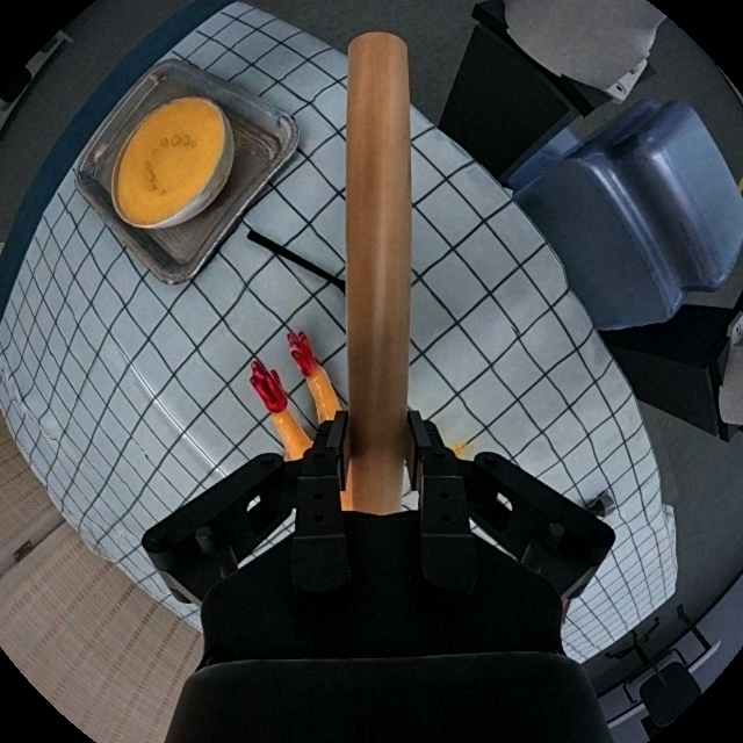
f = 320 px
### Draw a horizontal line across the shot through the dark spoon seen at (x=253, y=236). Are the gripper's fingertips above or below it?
Below

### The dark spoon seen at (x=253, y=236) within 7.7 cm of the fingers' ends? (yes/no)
No

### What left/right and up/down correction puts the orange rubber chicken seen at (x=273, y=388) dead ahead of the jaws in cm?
left by 6.2, up by 0.8

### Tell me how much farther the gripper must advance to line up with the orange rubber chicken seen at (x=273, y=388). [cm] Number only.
4.0

